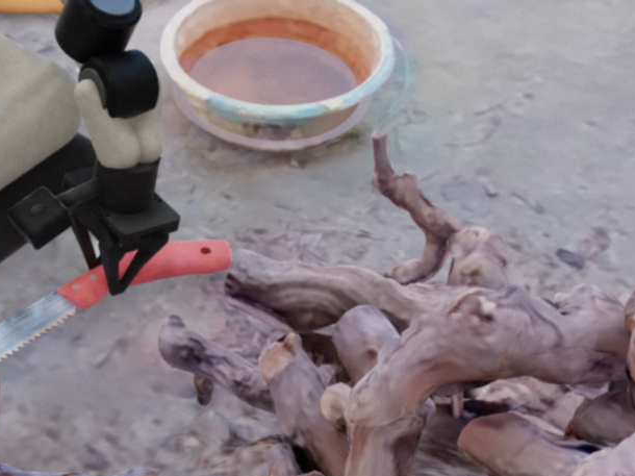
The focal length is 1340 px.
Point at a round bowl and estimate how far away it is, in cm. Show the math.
Position in the image: (264, 50)
Edge pixels: (168, 76), (389, 76)
Apparent size = 389 − 168 = 221 px
Actual size ≈ 23.5 cm
Depth = focal length × actual size ÷ apparent size = 1340 × 23.5 ÷ 221 = 142.5 cm
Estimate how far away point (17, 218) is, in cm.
116.0
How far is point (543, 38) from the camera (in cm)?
164.3
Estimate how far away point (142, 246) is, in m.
1.216
